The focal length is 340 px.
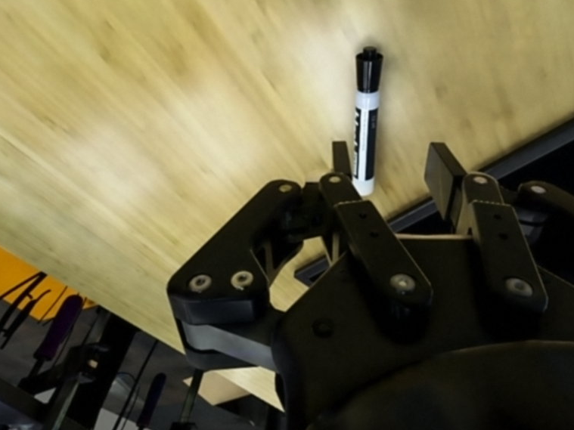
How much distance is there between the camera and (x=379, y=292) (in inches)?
3.01

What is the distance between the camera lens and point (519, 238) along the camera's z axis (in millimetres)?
85

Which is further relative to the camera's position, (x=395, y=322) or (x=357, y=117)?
(x=357, y=117)

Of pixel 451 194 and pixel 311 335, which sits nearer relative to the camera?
pixel 311 335

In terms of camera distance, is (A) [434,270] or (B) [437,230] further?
(B) [437,230]

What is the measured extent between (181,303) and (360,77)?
0.18m

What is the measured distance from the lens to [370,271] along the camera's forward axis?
0.265 ft

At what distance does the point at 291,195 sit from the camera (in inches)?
4.62

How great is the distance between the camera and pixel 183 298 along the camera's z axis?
0.08 metres

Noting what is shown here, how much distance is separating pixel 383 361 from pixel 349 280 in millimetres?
22

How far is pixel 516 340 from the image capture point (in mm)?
70

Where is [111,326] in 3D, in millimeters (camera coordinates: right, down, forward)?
(-303, 189, 668)

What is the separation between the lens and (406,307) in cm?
7.2

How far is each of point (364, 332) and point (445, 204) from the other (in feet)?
0.28

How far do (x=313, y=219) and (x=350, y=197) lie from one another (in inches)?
0.80

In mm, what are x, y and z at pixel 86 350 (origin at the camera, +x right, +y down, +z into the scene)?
(-245, 163, 480)

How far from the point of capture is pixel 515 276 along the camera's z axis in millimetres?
75
